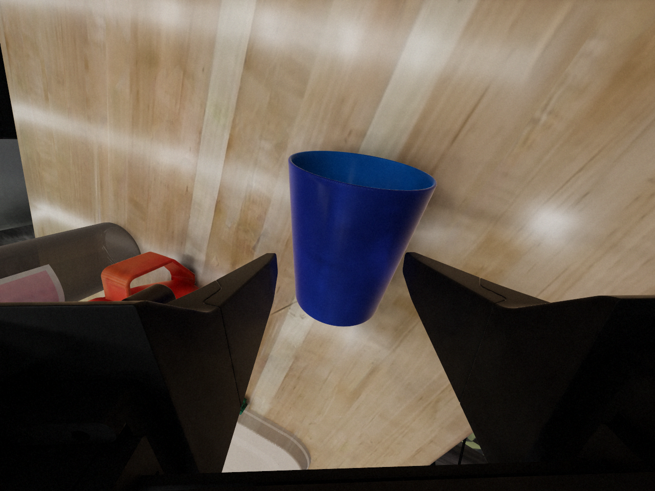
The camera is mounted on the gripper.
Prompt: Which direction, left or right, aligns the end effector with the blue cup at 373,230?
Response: Confirmed: right.

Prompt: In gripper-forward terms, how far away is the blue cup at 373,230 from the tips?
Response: 0.9 centimeters.

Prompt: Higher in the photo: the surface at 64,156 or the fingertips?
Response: The surface at 64,156 is higher in the photo.

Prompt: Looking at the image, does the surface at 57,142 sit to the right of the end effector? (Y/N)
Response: N.

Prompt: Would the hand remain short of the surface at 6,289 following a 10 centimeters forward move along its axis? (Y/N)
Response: N.

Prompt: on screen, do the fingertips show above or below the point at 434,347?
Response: The fingertips appear above the point at 434,347 in the photo.

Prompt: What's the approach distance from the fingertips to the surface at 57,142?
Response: The surface at 57,142: 20.7 centimeters.

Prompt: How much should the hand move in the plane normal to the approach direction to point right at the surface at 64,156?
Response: Move the gripper 29.6 centimeters to the left and 3.1 centimeters up.

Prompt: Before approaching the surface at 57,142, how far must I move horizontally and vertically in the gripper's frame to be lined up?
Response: Aligning the claw with the surface at 57,142 in the tool frame takes 29.9 centimeters to the left and 4.6 centimeters up.

